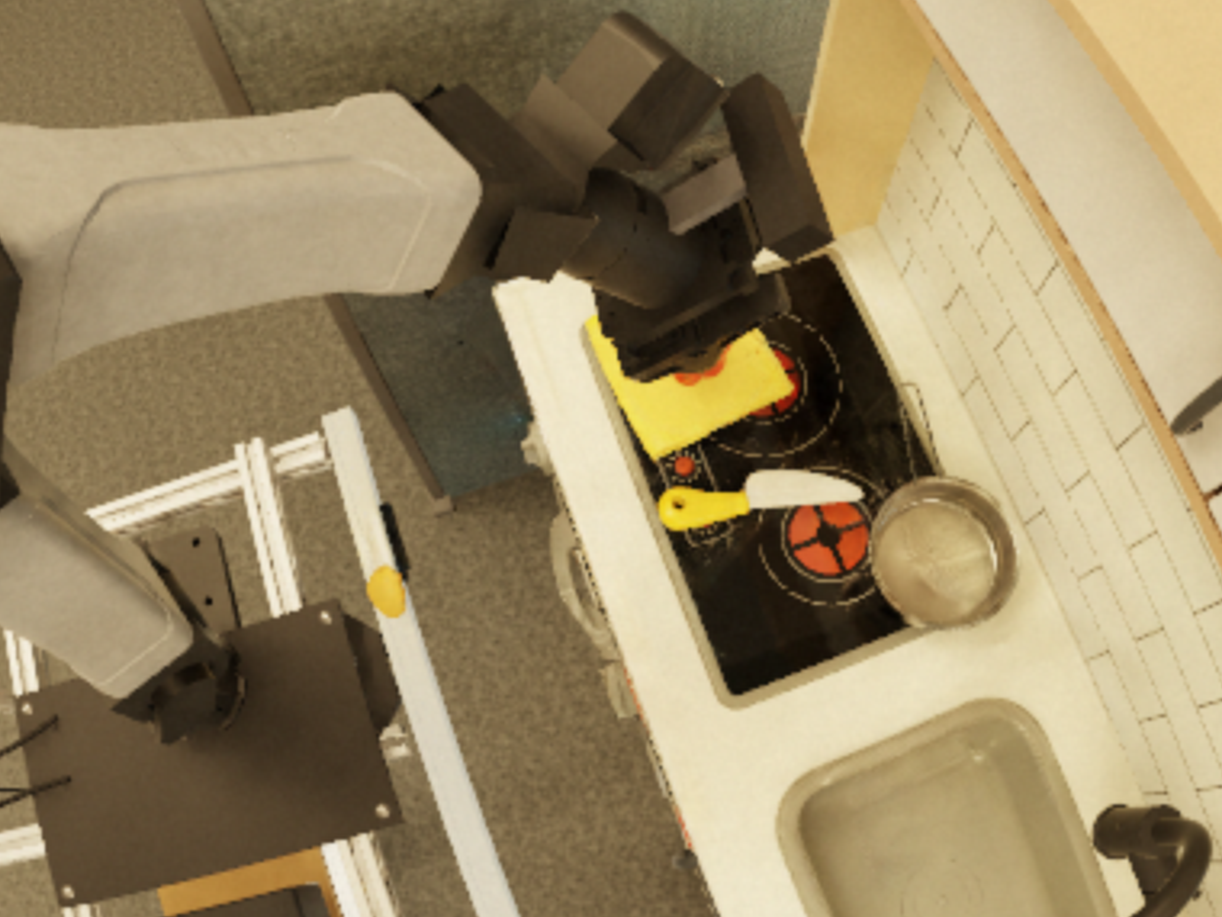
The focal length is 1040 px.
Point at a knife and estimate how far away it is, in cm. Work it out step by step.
Pixel: (693, 516)
Edges: (659, 510), (845, 480)
Size in pixels = sqrt((845 - 659)^2 + (510 - 480)^2) = 188 px
Physical size: about 12.3 cm
Distance from the camera = focal length * physical size / size in pixels = 1040 * 12.3 / 188 = 68.0 cm
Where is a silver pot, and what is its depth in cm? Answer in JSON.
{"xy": [975, 551], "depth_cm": 64.4}
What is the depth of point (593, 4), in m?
0.717
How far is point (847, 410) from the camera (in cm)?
68.4
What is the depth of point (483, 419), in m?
1.206
